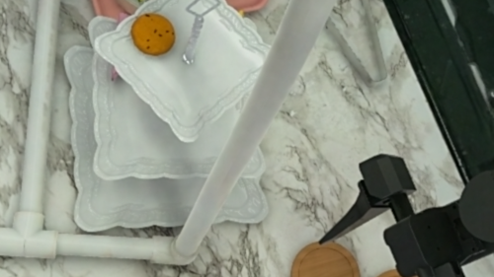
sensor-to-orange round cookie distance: 100 cm
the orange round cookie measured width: 4 cm
